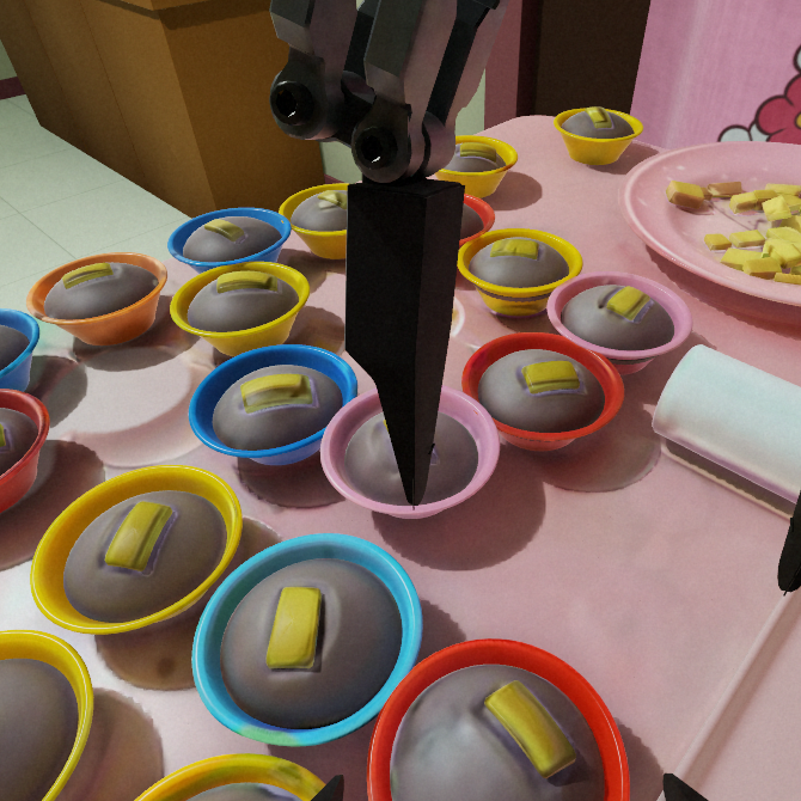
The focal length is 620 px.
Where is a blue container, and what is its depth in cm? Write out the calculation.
Position in the image: (206, 248)
Endpoints: (167, 247), (291, 229)
Size in pixels = √((291 − 167)² + (247 − 229)²) = 125 px
Physical size ≈ 7.7 cm
Depth = focal length × physical size / size in pixels = 620 × 7.7 / 125 = 38.2 cm
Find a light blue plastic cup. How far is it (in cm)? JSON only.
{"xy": [313, 546], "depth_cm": 23.5}
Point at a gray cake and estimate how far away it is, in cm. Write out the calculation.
Position in the image: (480, 772)
Endpoints: (390, 783), (604, 783)
Size in pixels = 604 − 390 = 214 px
Physical size ≈ 6.2 cm
Depth = focal length × physical size / size in pixels = 620 × 6.2 / 214 = 18.0 cm
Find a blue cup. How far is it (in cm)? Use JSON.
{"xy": [260, 359], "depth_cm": 31.7}
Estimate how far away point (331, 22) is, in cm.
8.0
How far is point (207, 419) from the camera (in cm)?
29.1
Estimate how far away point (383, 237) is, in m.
0.093
